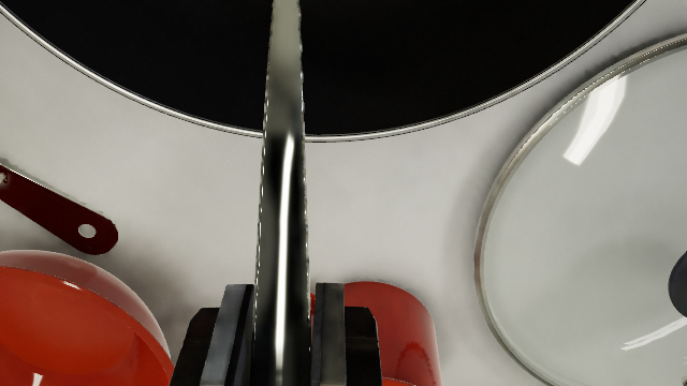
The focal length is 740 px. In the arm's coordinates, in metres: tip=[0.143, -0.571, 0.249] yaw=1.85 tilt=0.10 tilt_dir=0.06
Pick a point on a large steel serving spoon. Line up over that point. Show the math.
Large steel serving spoon: at (55, 204)
Where the gripper would land: (323, 34)
Error right in the image ~ -0.141 m
Error up in the image ~ -0.093 m
Image right, in the arm's axes = (cos(yaw), sin(yaw)) = (cos(1.85), sin(1.85)) = (-0.276, 0.961)
Image up, in the arm's axes = (-sin(yaw), cos(yaw)) = (-0.961, -0.276)
Move = error right * image right + error up * image up = -0.141 * (-0.276, 0.961) + (-0.093) * (-0.961, -0.276) = (0.128, -0.110) m
New position = tip + move = (0.143, -0.571) + (0.128, -0.110) = (0.271, -0.681) m
Length of the move = sqrt(0.128**2 + (-0.110)**2) = 0.169 m
Lined up already (within 0.02 m)? 0.169 >= 0.02, so no
